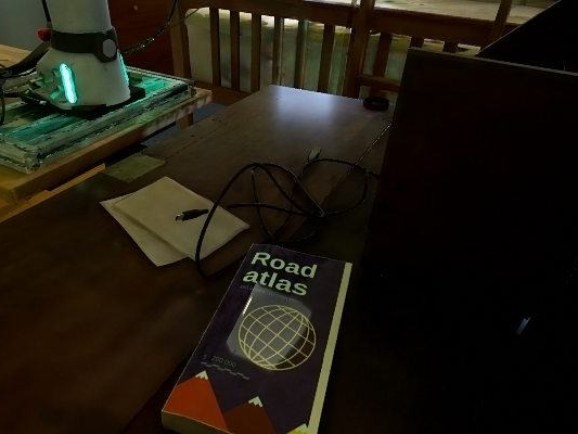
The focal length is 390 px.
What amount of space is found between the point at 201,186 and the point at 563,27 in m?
0.65

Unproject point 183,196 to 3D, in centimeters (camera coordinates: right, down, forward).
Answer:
(-14.2, -2.7, 52.1)

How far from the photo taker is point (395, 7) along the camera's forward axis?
200.4 centimetres

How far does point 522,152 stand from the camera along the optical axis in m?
0.29

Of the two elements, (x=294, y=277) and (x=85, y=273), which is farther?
(x=85, y=273)

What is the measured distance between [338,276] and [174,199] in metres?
0.26

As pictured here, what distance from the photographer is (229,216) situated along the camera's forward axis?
0.49m

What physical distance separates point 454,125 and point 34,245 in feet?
1.49

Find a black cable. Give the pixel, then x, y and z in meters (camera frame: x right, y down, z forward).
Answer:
(316, 153), at (0.042, -0.100, 0.623)

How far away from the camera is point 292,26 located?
1.48 metres

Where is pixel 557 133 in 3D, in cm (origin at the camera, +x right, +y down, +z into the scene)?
(18.1, -5.6, 27.5)

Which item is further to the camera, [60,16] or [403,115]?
[60,16]

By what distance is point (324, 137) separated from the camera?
71.6 centimetres

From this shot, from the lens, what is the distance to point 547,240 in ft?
1.02

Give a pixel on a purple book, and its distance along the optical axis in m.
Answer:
[285,318], 0.334 m

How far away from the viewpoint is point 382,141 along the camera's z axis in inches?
27.85

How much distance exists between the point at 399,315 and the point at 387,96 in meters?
1.18

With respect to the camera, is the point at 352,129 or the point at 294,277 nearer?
the point at 294,277

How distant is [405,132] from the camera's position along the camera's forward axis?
33.0 centimetres
